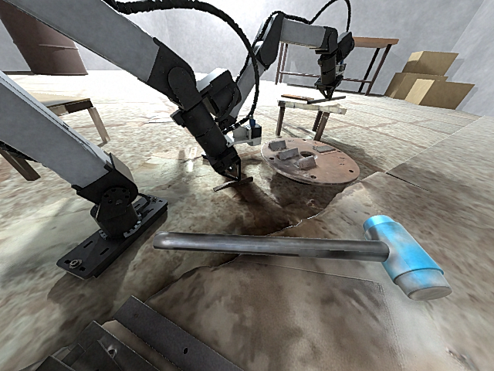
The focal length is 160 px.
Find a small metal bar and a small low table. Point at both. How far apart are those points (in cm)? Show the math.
Small metal bar: at (247, 179), depth: about 52.7 cm
Small low table: at (72, 102), depth: about 55.5 cm
Gap across the image: about 66.5 cm
Depth gap = 55.5 - 52.7 = 2.8 cm
Distance = sqrt(gap across the image^2 + depth gap^2) = sqrt(66.5^2 + 2.8^2) = 66.6 cm
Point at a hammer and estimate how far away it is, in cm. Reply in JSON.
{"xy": [397, 251], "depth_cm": 20.2}
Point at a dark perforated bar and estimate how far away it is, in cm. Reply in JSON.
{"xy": [162, 331], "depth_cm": 15.5}
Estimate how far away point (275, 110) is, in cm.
145.5
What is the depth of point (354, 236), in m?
0.271
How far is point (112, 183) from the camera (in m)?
0.257
